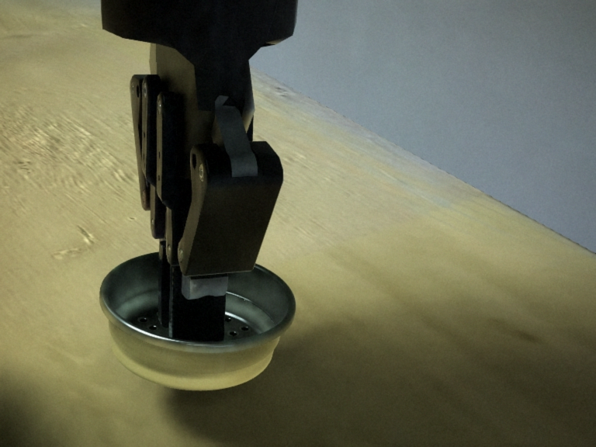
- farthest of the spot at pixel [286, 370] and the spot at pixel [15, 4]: the spot at pixel [15, 4]
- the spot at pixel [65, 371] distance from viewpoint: 46.7 centimeters
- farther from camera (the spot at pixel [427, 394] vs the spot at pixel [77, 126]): the spot at pixel [77, 126]
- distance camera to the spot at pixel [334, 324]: 52.3 centimeters
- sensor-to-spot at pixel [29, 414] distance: 43.6 centimeters
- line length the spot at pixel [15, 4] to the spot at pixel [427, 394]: 73.7 centimeters
